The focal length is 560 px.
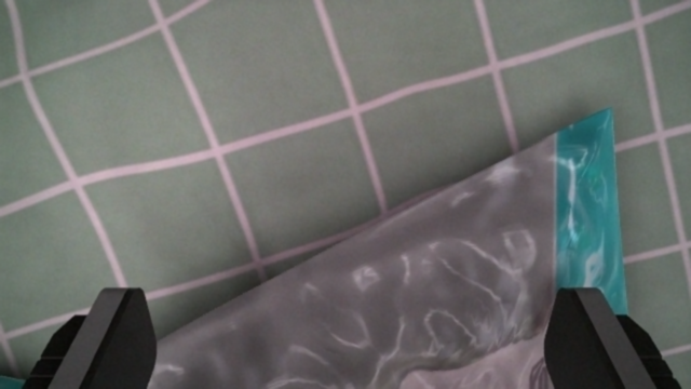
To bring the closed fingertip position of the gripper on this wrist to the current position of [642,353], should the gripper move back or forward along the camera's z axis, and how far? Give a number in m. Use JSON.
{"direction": "back", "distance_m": 0.022}

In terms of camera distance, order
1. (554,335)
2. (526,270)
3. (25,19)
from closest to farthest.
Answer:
1. (554,335)
2. (526,270)
3. (25,19)

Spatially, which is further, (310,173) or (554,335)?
(310,173)

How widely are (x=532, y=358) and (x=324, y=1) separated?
130 mm

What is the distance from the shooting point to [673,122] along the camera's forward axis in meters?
0.191

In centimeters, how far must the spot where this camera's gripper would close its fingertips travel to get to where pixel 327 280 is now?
4.9

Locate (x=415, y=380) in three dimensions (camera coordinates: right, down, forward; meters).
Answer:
(0.021, 0.056, 0.169)

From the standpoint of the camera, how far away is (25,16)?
184 millimetres

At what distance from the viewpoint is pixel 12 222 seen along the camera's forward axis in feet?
0.645

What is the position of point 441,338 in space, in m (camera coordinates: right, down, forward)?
(0.028, 0.042, 0.165)

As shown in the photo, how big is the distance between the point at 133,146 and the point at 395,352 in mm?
111

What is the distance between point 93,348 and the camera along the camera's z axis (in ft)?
0.319

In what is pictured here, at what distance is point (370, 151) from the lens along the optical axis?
7.57 inches

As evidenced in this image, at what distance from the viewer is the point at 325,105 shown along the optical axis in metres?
0.189

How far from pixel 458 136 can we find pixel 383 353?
0.253 ft

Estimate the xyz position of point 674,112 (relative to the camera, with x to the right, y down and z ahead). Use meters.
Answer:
(0.112, -0.028, 0.190)

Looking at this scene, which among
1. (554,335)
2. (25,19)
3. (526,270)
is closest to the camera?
(554,335)

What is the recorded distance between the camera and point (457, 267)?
0.169 m

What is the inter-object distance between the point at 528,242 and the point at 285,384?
8.3 centimetres

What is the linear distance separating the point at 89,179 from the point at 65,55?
42mm

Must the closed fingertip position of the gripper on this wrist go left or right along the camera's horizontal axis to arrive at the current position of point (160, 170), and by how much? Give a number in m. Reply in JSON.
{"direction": "left", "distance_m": 0.065}

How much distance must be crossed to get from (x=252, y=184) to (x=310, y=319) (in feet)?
0.175

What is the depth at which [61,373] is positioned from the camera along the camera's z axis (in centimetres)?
9.3

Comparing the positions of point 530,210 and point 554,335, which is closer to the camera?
point 554,335

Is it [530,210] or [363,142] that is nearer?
[530,210]

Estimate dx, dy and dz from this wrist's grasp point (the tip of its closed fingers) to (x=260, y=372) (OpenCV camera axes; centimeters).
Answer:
(-2.7, 3.1, 4.6)

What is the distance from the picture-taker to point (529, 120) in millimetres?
191
